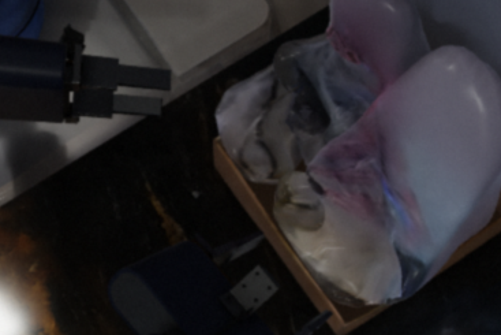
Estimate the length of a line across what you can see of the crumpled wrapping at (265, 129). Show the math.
Real size ≈ 10.5 cm
Edge pixels: (239, 82), (289, 172)
Apparent size = sqrt((289 - 239)^2 + (172 - 82)^2) = 103 px
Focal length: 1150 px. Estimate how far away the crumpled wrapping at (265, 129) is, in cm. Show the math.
Depth = focal length * real size / apparent size = 1150 * 10.5 / 103 = 117.2 cm
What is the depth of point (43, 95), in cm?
107.0
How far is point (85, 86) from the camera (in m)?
1.068
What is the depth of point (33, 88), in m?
1.049
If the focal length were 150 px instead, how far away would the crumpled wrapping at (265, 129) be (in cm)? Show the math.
Depth = focal length * real size / apparent size = 150 * 10.5 / 103 = 15.3 cm
